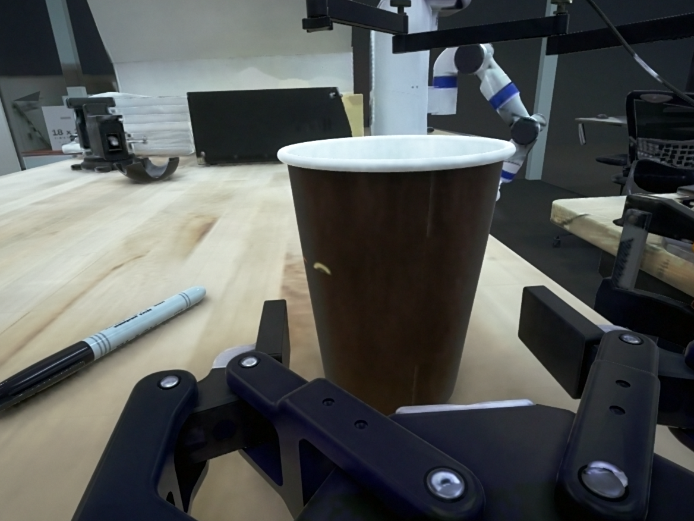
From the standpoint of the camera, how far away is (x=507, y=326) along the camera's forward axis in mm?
248

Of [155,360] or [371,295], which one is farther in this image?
[155,360]

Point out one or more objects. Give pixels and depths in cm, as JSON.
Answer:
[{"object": "small curved bracket", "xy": [137, 168], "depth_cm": 70.7}, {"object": "black stand", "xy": [94, 121], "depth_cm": 85.5}, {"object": "marker pen", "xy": [150, 315], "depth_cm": 24.9}, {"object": "black box", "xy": [255, 129], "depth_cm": 89.4}, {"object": "dark brown paper cup", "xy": [433, 215], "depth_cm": 13.7}]

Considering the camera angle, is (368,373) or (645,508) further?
(368,373)

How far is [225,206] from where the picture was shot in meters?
0.551

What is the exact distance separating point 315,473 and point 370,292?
0.070 metres

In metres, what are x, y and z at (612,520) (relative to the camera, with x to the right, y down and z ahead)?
(0.038, 0.037, 0.061)

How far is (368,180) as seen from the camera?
0.132 m

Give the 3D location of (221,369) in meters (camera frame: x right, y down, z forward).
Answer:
(-0.034, 0.029, 0.114)

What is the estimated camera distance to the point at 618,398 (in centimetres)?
8.4

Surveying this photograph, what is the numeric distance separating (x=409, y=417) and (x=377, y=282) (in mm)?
63

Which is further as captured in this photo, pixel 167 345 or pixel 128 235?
pixel 128 235

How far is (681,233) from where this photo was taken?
0.342m

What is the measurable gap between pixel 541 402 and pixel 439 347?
6.0 centimetres

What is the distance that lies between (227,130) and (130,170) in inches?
9.60

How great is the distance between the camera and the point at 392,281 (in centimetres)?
14.6

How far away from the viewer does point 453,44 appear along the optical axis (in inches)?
25.97

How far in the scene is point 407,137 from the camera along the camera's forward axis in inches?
8.01
